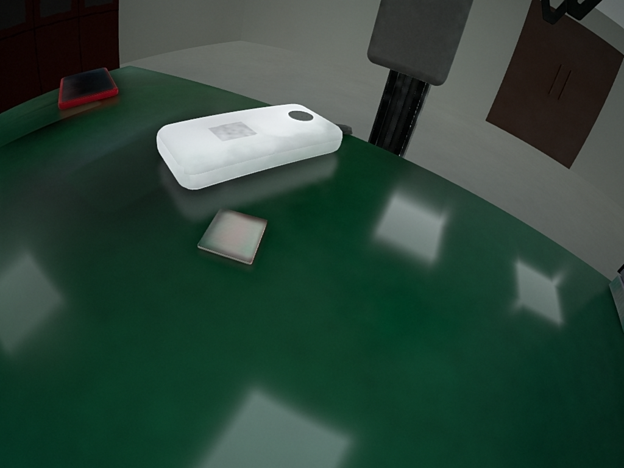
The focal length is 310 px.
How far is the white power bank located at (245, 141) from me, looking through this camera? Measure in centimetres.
~20.7 centimeters

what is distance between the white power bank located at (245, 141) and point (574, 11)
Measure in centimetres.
~30.4 centimeters

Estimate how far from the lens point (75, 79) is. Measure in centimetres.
~32.6 centimeters

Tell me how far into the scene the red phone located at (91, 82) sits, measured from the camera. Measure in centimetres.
~31.6 centimeters

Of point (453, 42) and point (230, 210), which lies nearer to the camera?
Point (230, 210)

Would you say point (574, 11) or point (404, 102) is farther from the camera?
Point (404, 102)

